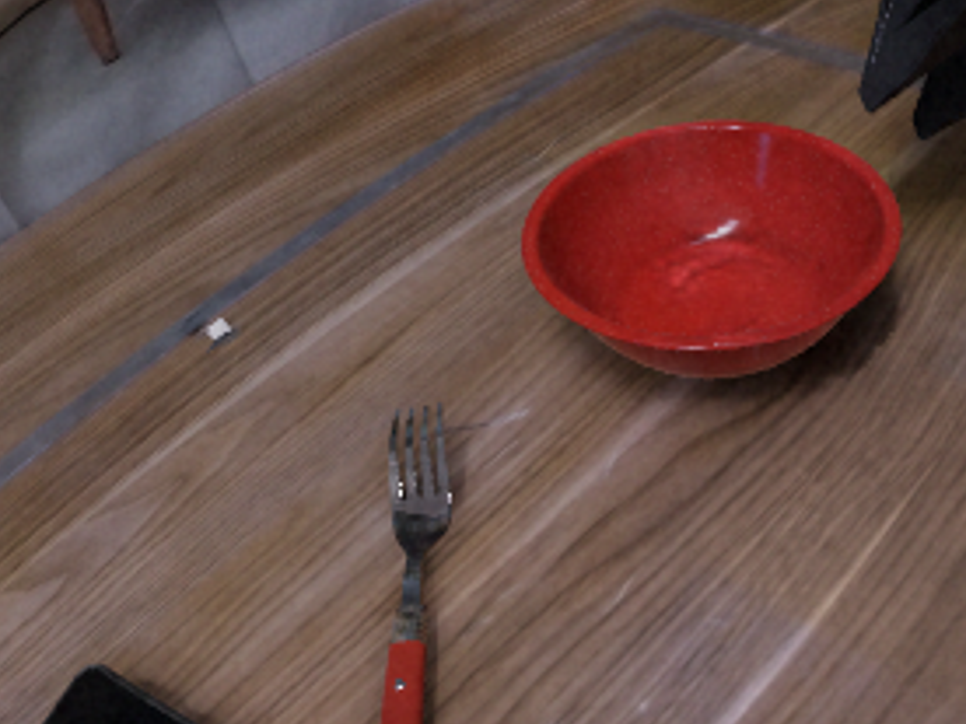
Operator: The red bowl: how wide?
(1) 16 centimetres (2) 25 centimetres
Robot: 1
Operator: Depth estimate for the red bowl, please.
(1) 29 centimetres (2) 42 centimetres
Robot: 2
